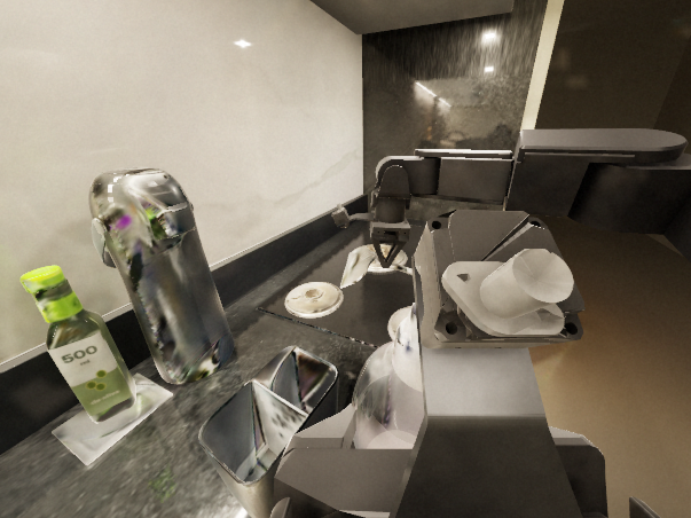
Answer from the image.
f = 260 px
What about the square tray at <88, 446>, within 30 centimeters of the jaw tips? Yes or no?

No

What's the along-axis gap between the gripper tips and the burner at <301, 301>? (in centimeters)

Approx. 41.2 centimeters

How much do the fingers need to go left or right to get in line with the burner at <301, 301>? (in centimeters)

16.9 centimeters to the left

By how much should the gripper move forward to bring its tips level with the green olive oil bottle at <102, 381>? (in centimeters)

Approx. 17.3 centimeters

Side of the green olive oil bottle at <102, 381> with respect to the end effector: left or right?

Left

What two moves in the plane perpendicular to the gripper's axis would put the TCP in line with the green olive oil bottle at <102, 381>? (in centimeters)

36.4 centimeters to the left; 6.8 centimeters down

